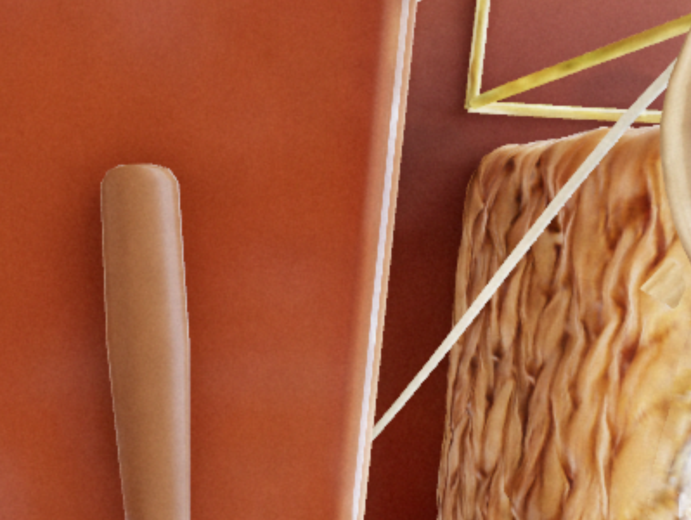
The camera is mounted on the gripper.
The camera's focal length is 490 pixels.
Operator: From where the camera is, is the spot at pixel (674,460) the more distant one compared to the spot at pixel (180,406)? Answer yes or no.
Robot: Yes.
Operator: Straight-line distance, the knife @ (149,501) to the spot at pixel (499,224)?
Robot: 178 mm.
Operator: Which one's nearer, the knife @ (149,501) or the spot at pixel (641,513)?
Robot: The knife @ (149,501).
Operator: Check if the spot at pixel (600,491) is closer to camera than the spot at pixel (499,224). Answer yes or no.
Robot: Yes.
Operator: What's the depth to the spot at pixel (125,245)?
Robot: 95 mm.
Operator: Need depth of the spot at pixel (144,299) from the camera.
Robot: 97 mm.
